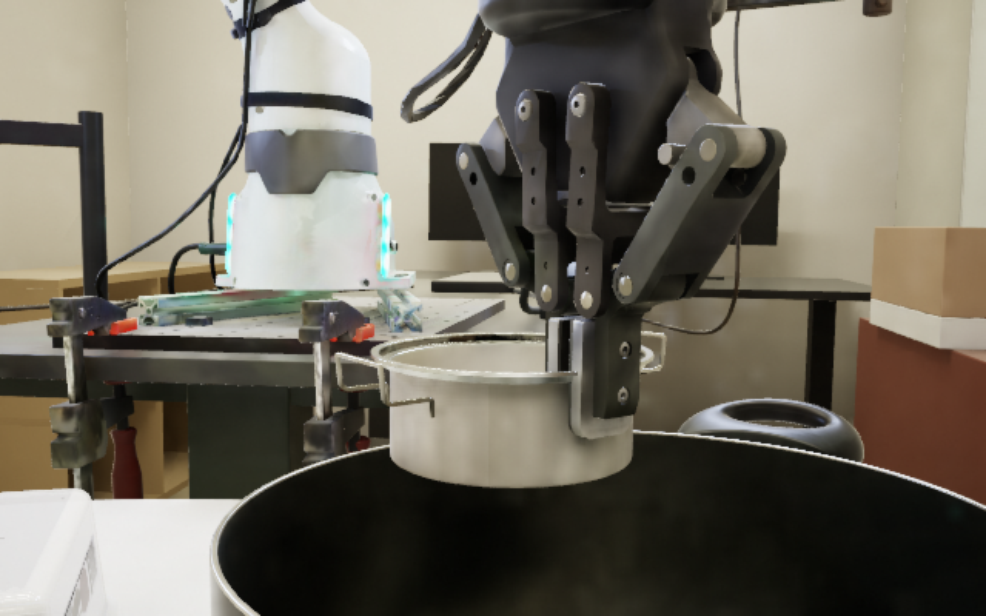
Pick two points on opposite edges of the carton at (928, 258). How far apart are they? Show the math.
Real span ≈ 17.1 cm
Endpoints: (928, 226), (928, 313)
Apparent span = 313 - 226 = 87 px
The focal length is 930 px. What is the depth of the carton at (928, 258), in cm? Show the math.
Depth = focal length × real span / apparent span = 930 × 17.1 / 87 = 182.8 cm
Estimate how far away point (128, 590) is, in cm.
49.7
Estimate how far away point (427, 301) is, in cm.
111.9
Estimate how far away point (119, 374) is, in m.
0.70
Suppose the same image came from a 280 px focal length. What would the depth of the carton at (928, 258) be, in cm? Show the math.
Depth = focal length × real span / apparent span = 280 × 17.1 / 87 = 55.0 cm
